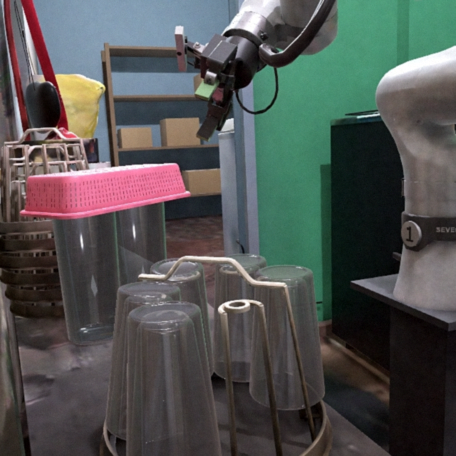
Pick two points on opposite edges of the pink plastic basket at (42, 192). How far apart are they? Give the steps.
Real span ~ 23.2 cm
Edges: (25, 200), (183, 183)
Span in pixels = sqrt((183 - 25)**2 + (200 - 183)**2) = 159 px
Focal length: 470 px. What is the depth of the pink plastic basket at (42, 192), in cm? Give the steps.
Depth = focal length * real span / span in pixels = 470 * 23.2 / 159 = 68.6 cm
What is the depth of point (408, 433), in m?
0.847
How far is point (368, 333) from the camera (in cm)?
152.0
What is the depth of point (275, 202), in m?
1.728
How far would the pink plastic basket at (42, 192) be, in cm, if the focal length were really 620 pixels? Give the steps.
Depth = focal length * real span / span in pixels = 620 * 23.2 / 159 = 90.5 cm
